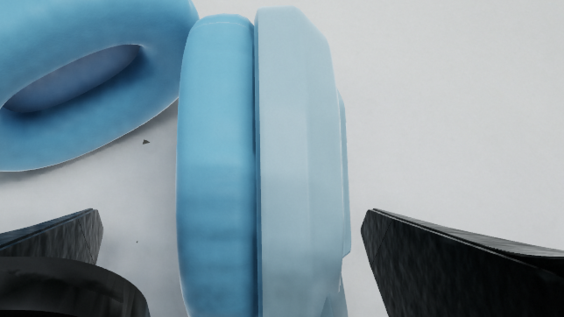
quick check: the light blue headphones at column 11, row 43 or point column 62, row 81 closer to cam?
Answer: The light blue headphones at column 11, row 43 is closer.
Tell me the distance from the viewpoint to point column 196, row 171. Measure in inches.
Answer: Point column 196, row 171 sits about 4.0 inches away.
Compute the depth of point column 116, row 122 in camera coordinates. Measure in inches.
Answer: 6.9 inches from the camera.
